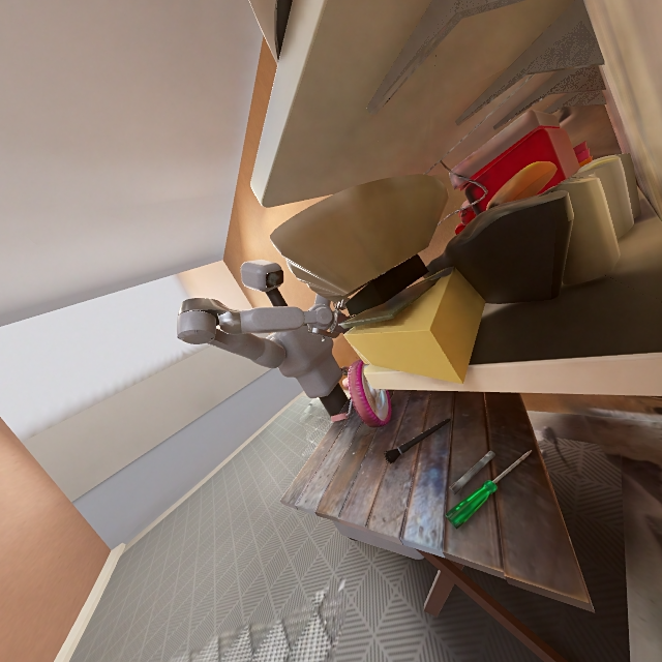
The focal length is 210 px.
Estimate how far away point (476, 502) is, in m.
0.368
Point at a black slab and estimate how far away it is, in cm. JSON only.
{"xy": [374, 297], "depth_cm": 31.4}
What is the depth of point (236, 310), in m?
0.604
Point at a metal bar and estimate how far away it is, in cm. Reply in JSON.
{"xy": [457, 484], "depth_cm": 40.9}
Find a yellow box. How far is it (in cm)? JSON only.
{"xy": [413, 338], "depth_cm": 21.9}
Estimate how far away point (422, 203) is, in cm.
25.6
